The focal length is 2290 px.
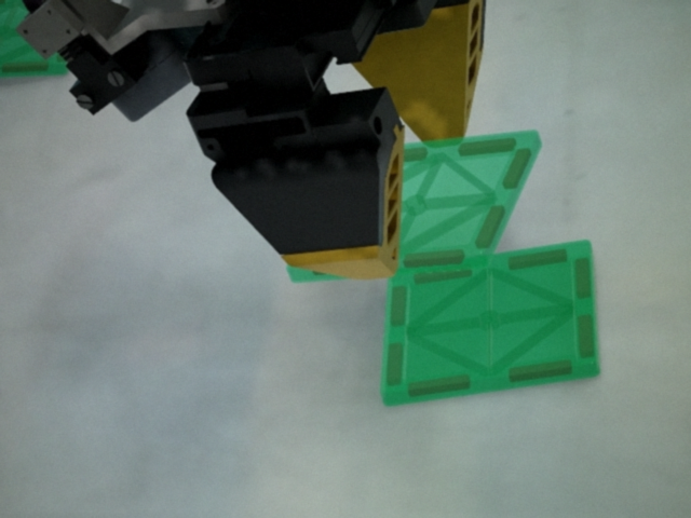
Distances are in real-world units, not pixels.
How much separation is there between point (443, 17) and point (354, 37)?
0.305 ft

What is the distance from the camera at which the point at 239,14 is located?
29.43 inches

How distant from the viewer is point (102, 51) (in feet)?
2.573

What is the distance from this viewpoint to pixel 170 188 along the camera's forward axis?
93.6cm

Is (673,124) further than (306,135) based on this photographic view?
Yes

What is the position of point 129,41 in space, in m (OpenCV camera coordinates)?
(-0.073, -0.073, 0.772)

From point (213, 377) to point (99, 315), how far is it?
2.80 inches

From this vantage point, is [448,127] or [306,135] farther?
[448,127]

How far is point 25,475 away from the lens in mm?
795

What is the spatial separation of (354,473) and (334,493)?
1.1 centimetres

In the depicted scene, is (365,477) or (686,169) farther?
(686,169)

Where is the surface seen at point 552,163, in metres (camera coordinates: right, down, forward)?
(0.080, -0.037, 0.885)

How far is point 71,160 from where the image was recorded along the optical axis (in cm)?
97.5

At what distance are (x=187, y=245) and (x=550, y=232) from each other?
14.6cm

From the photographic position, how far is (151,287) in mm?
877

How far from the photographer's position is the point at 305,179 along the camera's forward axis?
0.728 metres

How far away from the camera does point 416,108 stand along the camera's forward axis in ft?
2.717
